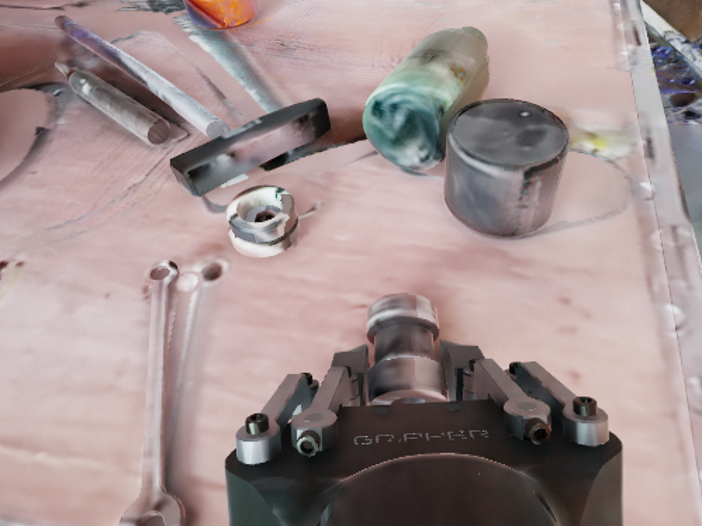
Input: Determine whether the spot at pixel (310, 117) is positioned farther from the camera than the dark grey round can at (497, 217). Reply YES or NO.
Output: YES
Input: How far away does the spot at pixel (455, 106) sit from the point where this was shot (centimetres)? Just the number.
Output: 29
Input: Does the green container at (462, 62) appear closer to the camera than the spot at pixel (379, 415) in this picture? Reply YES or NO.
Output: NO
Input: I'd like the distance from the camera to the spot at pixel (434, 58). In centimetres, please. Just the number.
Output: 30
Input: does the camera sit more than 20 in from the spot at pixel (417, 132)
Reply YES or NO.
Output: NO
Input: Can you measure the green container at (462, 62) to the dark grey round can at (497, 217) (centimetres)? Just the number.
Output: 11
